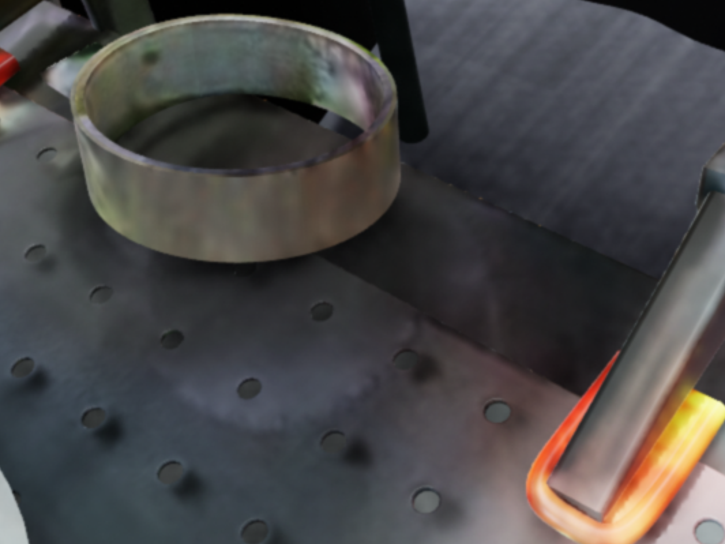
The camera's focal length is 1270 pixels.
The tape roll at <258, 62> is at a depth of 36.5 centimetres.
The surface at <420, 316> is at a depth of 29.4 centimetres.
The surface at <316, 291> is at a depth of 30.4 centimetres.
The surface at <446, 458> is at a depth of 26.9 centimetres.
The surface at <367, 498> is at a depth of 26.6 centimetres.
